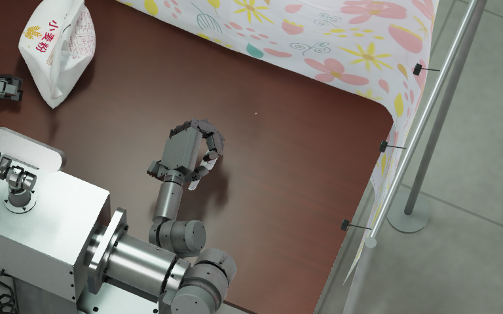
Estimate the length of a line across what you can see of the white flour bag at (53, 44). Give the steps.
True span ≈ 16.8 cm
Opposite edges: (25, 26), (87, 66)
Span in the image = √((87 - 25)² + (66 - 26)²) = 74 px
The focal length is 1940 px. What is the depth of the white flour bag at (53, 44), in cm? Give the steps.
Depth = focal length × true span / span in the image = 1940 × 16.8 / 74 = 440.4 cm
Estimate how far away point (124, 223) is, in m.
3.91
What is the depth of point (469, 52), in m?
5.50
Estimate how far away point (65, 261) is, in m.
3.81
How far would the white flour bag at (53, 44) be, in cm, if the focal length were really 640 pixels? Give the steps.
Depth = focal length × true span / span in the image = 640 × 16.8 / 74 = 145.3 cm
